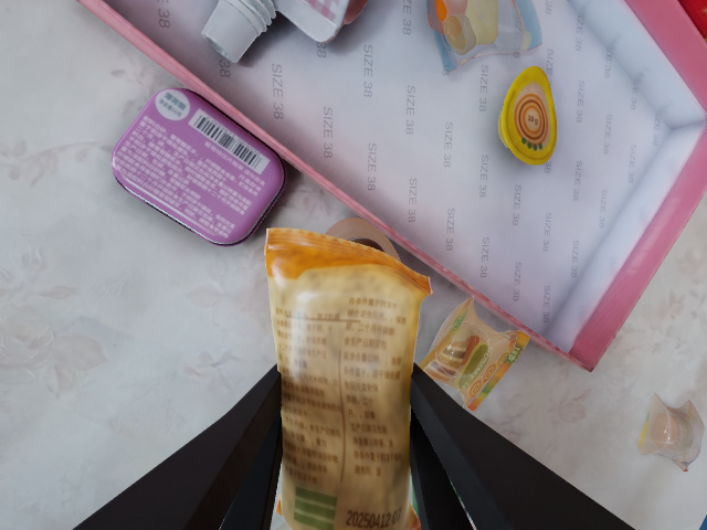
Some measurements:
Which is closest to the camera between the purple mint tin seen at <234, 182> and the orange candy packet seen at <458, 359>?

The purple mint tin

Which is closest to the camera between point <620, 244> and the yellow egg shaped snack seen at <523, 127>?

The yellow egg shaped snack seen at <523, 127>

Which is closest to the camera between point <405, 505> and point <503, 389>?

Point <405, 505>

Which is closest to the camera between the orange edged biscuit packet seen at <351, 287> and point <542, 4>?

The orange edged biscuit packet seen at <351, 287>

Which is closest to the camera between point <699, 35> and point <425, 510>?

Point <425, 510>

